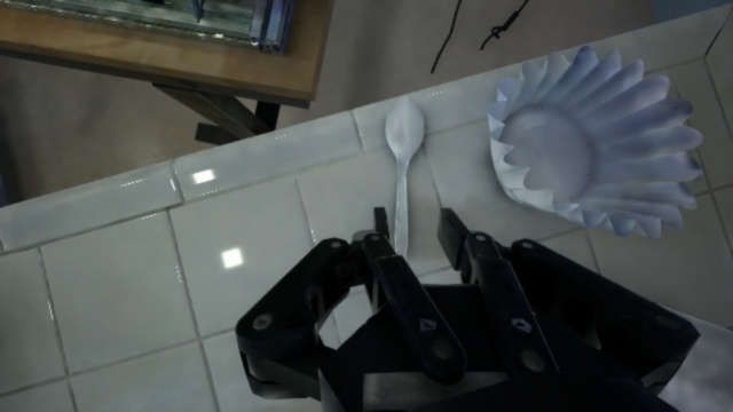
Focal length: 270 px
At what distance from the camera does the white plastic teaspoon seen at (408, 132) appear in inches?
From the look of it, the white plastic teaspoon seen at (408, 132) is 8.4 in from the camera.
quick q: point (730, 346) under 2.7 in from the cam?
No
Camera-to-point (23, 149) range in inches?
The camera depth at point (23, 149) is 45.4 in.
How much distance lies between the fluted white container seen at (601, 152) and the white plastic teaspoon seen at (408, 132), point to point in inches?
The white plastic teaspoon seen at (408, 132) lies at a distance from the fluted white container seen at (601, 152) of about 6.3 in.
Point (64, 90) or point (732, 236): which one is farther away from the camera?
Of point (64, 90) and point (732, 236), the camera is farther from point (64, 90).
Find out if the fluted white container seen at (601, 152) is farther than 4 in from the camera
Yes
I want to know how far point (339, 129) is from the camera. Measure in inches.
The estimated depth of point (339, 129) from the camera is 8.8 in.
